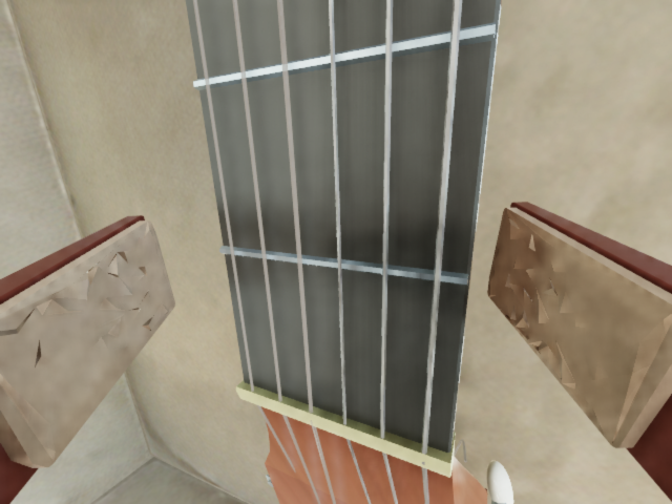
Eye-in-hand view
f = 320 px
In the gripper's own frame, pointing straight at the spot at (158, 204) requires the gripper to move down.
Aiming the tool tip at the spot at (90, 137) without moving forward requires 19.0 cm to the left and 0.9 cm up.
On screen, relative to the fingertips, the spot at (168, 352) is lower.
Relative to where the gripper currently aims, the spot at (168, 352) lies 15.2 cm to the left and 17.7 cm down.
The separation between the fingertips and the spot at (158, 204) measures 21.8 cm.
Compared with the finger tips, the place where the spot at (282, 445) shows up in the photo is lower.
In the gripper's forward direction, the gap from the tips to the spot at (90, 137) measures 20.3 cm.
